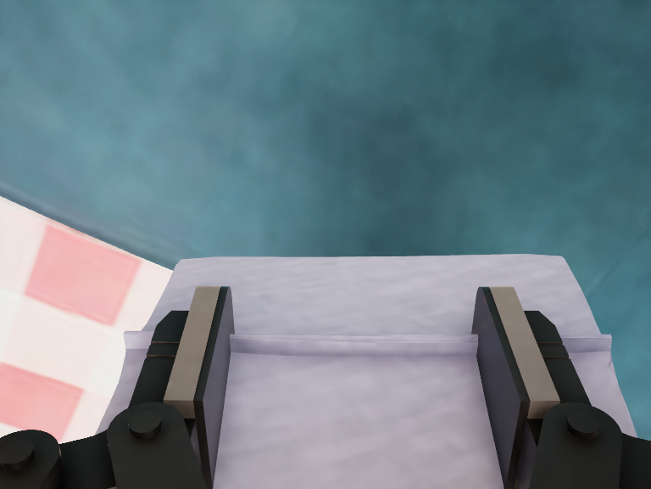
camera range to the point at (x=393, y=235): 299 millimetres
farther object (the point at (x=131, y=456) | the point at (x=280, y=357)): the point at (x=280, y=357)
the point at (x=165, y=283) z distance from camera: 311 millimetres
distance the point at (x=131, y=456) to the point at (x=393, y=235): 197 millimetres
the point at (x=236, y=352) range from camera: 159 millimetres
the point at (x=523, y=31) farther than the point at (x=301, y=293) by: 73 millimetres
